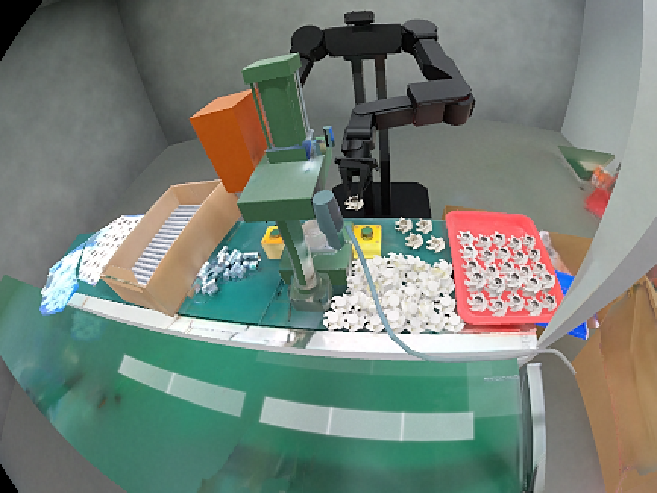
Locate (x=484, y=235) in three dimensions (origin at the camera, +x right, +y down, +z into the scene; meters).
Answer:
(0.415, -0.033, 0.661)

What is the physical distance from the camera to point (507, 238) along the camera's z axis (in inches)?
25.25

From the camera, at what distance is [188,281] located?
2.274 feet

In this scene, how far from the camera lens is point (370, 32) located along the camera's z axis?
0.75 m

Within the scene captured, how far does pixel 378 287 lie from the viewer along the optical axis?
0.56 metres

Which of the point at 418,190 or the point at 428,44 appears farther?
the point at 418,190

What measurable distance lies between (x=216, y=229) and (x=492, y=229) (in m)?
0.79

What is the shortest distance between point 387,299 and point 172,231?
72.3 centimetres

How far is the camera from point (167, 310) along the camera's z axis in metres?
0.62

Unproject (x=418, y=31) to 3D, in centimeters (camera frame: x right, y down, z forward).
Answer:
(27.7, -72.3, 69.8)

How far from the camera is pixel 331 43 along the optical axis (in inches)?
31.42

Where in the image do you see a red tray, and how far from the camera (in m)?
(458,219), 0.704 m

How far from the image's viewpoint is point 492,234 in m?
0.66

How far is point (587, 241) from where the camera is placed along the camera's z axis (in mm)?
936

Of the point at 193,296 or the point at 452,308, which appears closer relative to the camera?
the point at 452,308

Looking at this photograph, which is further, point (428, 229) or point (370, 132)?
point (428, 229)

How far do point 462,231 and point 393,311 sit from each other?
0.33m

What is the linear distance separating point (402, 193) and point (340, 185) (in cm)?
40.6
